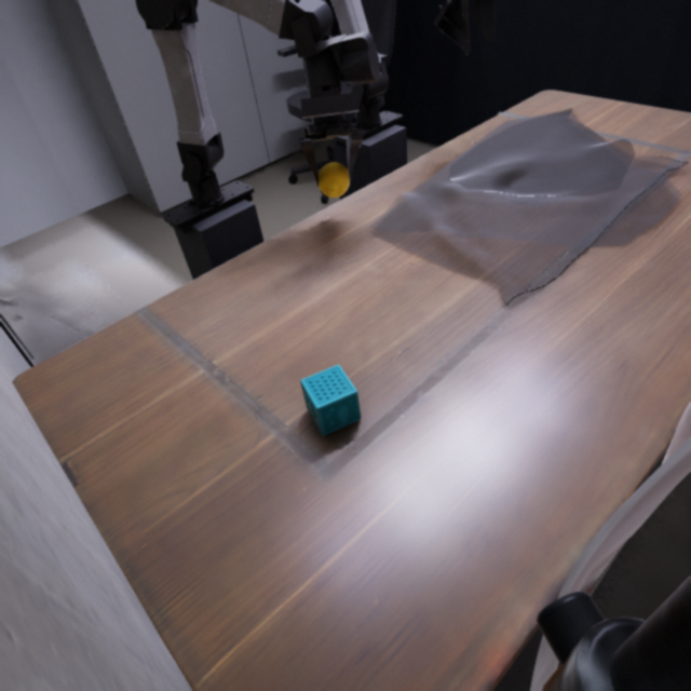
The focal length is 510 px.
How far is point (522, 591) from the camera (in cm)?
47.9
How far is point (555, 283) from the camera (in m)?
0.805
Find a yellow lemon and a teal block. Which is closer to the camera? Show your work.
Yellow lemon: pixel (332, 177), depth ~ 93.0 cm
Teal block: pixel (333, 396), depth ~ 61.0 cm
Depths: 61.0 < 93.0
Closer: teal block
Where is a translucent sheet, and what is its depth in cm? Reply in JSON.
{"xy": [502, 238], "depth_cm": 90.6}
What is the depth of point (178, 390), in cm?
72.3
